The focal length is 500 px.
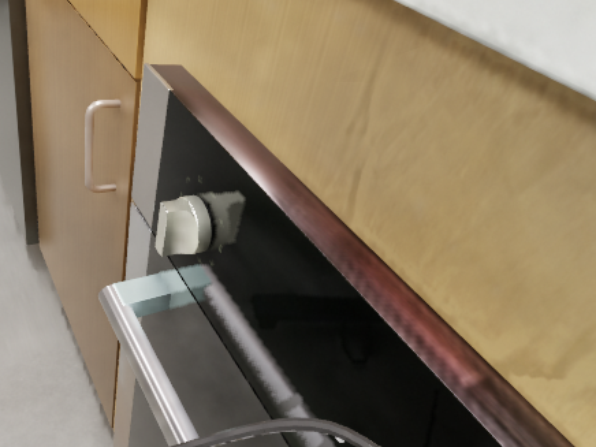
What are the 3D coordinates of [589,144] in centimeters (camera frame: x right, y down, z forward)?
(9.3, -2.5, 16.4)

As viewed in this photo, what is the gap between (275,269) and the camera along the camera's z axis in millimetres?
267

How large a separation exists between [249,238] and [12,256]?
1.09 m

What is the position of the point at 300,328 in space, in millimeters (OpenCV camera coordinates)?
(1, 54, 257)

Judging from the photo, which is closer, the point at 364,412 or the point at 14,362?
the point at 364,412

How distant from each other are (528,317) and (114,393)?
0.68 metres

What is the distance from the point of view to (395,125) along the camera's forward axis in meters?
0.23

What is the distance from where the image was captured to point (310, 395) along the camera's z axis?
25.8cm

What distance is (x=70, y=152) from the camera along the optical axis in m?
0.70

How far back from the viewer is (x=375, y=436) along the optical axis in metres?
0.22

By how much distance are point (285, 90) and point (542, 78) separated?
14.8cm

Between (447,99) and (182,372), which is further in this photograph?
(182,372)

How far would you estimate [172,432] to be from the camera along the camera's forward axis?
30.1 centimetres

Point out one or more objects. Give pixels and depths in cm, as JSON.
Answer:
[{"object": "dishwasher door", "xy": [10, 107], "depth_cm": 91.3}, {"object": "oven knob", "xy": [181, 235], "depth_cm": 31.7}]

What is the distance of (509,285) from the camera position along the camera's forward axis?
194 mm

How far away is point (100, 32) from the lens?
0.51 metres

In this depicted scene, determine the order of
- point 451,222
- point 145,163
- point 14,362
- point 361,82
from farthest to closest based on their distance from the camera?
point 14,362 > point 145,163 > point 361,82 > point 451,222

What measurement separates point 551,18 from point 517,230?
0.07 m
